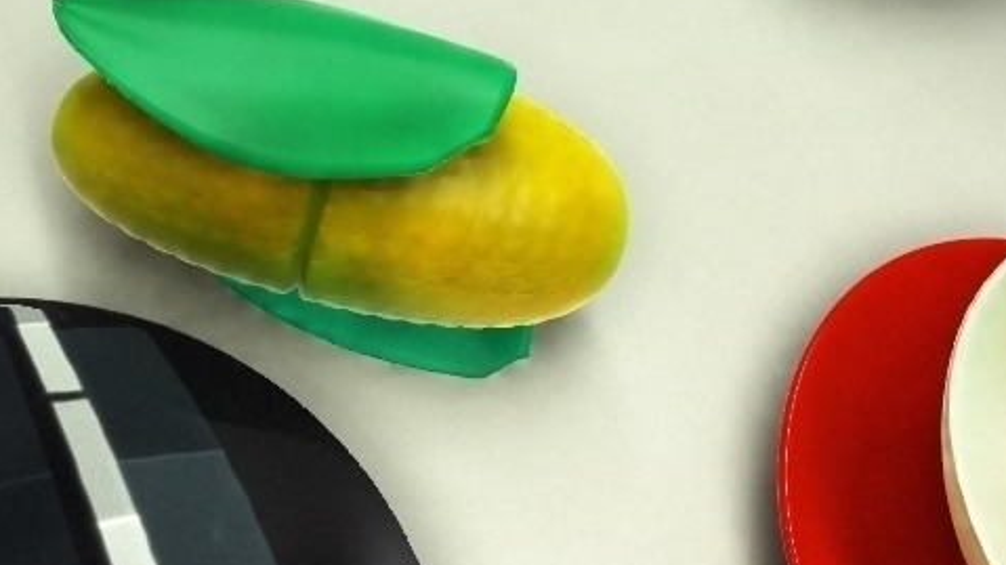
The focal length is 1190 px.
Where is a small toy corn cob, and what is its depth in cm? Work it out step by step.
Position in the image: (250, 164)
Edges: (69, 89), (619, 265)
Apparent span = sqrt((619 - 69)^2 + (265 - 89)^2) = 577 px
Real span ≈ 7.7 cm
Depth = focal length * real span / apparent span = 1190 * 7.7 / 577 = 15.9 cm
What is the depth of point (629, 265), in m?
0.198
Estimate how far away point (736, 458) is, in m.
0.186
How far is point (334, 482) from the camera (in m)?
0.160
